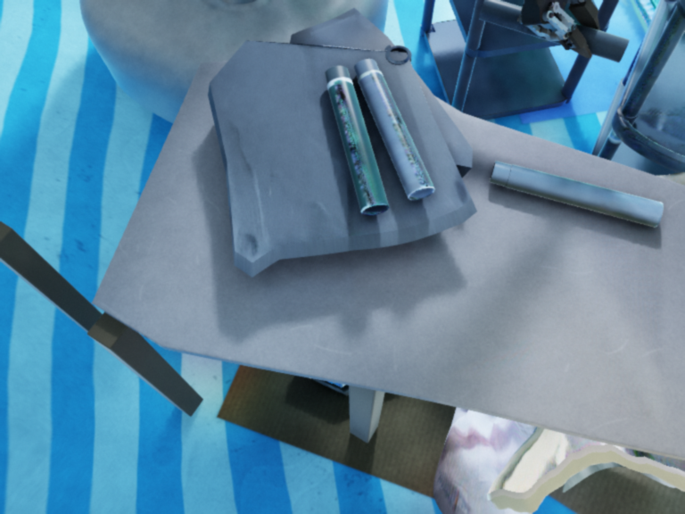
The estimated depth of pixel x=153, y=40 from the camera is 1063 mm.
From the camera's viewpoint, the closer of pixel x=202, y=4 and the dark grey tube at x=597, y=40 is the dark grey tube at x=597, y=40.
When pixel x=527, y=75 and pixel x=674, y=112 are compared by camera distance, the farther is pixel x=527, y=75.
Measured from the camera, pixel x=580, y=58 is 1206 mm away.
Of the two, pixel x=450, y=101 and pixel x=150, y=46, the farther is pixel x=450, y=101.
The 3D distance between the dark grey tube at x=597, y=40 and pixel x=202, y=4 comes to 702 mm.
